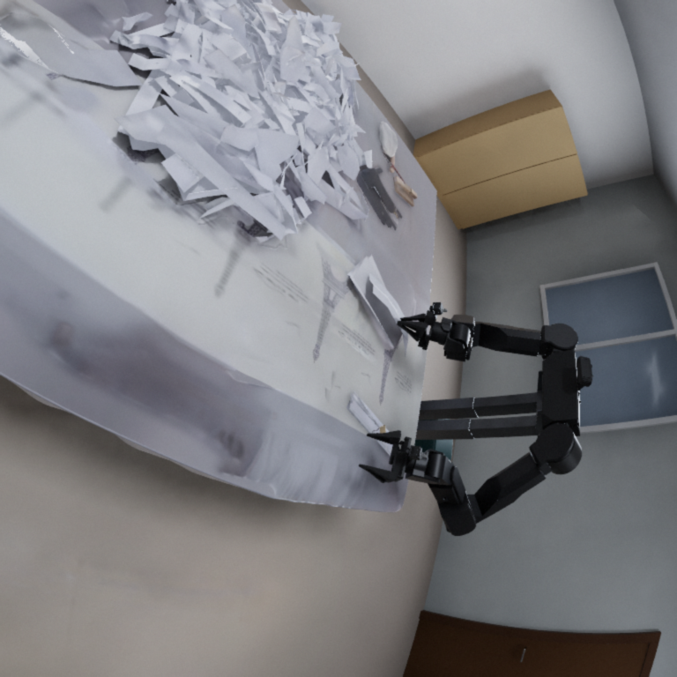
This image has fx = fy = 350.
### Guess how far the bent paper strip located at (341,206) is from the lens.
approximately 101.9 cm

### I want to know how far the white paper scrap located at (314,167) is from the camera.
approximately 92.6 cm

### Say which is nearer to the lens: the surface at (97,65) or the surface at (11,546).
the surface at (97,65)

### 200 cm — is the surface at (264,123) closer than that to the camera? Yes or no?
yes

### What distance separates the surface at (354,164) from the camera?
approximately 101.8 cm

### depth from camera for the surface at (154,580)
approximately 100.8 cm

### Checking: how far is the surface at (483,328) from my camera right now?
approximately 118.7 cm

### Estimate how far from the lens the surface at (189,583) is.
approximately 111.4 cm

